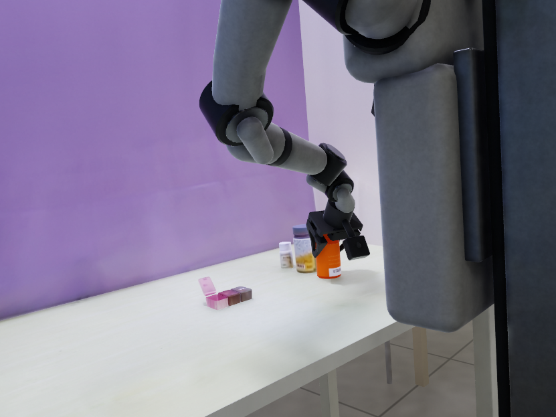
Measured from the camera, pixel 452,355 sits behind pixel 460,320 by 1.78 metres.
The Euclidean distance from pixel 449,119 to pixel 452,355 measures 2.07 metres.
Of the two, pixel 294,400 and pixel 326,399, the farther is pixel 294,400.
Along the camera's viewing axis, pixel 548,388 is 0.49 metres out.
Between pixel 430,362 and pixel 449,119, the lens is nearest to pixel 449,119.
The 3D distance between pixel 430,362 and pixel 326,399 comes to 0.93 metres.
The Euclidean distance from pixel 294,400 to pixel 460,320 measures 1.65 metres.
